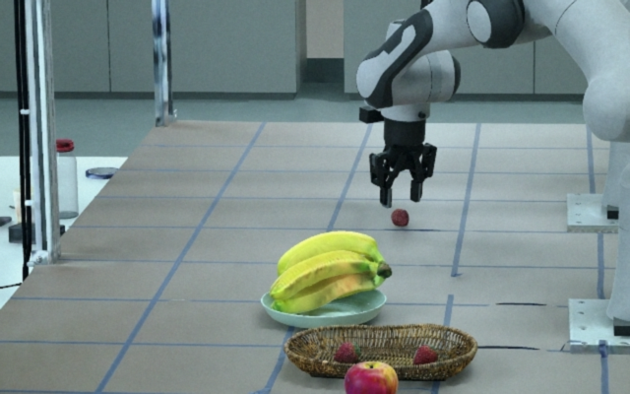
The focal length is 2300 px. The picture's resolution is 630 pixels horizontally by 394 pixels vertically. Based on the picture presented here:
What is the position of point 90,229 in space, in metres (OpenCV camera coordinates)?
(-0.411, 0.060, 4.206)

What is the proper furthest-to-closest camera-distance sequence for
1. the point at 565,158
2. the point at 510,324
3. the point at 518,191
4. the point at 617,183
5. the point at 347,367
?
the point at 565,158 → the point at 518,191 → the point at 617,183 → the point at 510,324 → the point at 347,367

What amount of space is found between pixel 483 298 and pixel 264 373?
51.7 cm

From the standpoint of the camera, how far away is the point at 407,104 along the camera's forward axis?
13.404ft

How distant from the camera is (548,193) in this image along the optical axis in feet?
14.56

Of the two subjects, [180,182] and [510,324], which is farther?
[180,182]

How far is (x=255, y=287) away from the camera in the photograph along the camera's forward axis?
3810 millimetres

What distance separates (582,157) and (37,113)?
1327 mm

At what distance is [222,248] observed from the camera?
159.84 inches

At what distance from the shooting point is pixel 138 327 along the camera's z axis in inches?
141.28

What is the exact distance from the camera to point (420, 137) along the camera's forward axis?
162.46 inches

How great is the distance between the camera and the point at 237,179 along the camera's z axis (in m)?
4.59

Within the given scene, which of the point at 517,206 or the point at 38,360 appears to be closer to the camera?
the point at 38,360

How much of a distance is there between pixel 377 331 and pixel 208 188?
40.96 inches

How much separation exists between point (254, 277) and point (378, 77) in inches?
15.99

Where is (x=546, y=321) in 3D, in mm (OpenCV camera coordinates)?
(362, 194, 3591)

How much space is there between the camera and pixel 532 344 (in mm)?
3474
